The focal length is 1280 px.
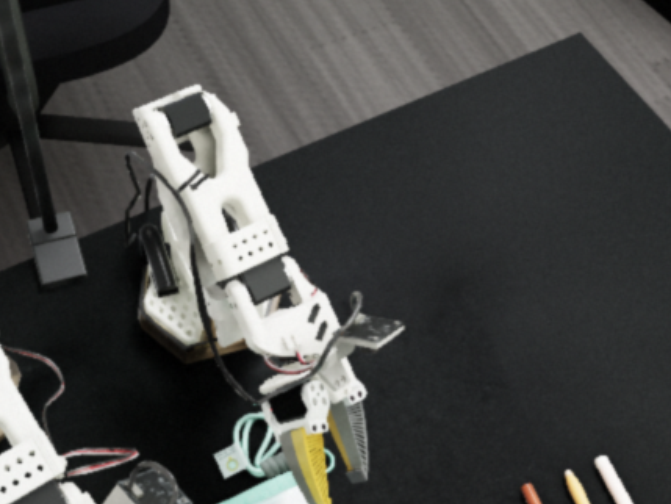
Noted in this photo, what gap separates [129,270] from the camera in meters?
1.120

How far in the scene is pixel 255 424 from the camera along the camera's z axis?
1.039 metres

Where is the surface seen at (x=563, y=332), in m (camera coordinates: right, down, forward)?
(0.197, 0.069, 1.105)

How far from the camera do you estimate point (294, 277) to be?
92.2 centimetres

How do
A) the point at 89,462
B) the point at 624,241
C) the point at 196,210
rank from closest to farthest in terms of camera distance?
the point at 196,210
the point at 89,462
the point at 624,241

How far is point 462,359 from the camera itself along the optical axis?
3.559ft

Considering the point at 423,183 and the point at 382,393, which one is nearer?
the point at 382,393

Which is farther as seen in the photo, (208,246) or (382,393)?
(382,393)

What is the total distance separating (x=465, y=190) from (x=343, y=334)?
1.168 ft

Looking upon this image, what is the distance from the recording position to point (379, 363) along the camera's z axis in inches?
42.45

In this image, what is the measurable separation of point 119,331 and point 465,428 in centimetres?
30.1

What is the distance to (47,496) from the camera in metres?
0.766

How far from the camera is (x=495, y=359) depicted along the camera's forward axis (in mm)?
1086

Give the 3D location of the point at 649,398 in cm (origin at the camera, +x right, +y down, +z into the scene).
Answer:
(26.3, 12.2, 107.2)

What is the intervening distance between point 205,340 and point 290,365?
0.492ft

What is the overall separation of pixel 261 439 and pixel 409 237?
24.0 cm

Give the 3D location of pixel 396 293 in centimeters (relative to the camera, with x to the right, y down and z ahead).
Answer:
(5.3, 3.6, 112.0)

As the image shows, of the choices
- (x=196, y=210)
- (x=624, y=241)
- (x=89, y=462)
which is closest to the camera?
(x=196, y=210)

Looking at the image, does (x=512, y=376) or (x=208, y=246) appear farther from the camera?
(x=512, y=376)

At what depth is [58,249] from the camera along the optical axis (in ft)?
3.669

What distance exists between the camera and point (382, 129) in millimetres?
1229

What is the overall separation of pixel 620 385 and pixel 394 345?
0.192 m

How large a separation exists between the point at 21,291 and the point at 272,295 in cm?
29.3
